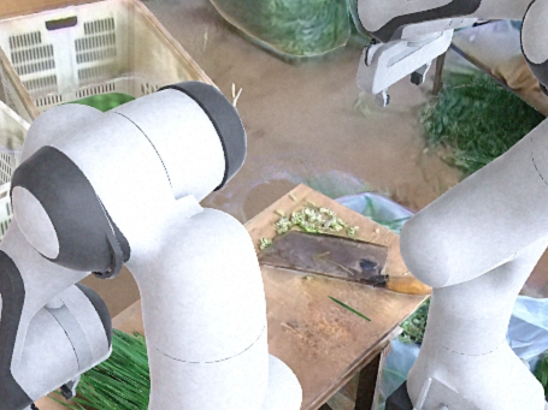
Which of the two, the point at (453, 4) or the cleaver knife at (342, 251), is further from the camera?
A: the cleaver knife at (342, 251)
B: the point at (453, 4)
A
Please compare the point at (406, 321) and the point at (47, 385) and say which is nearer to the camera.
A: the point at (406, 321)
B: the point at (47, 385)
B
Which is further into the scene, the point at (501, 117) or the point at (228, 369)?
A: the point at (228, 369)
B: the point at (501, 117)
B
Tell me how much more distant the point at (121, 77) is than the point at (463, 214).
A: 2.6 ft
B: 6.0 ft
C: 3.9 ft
B
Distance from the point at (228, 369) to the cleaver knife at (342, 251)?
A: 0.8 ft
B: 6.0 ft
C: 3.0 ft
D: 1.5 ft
C
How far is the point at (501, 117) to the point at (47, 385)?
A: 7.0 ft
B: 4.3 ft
A
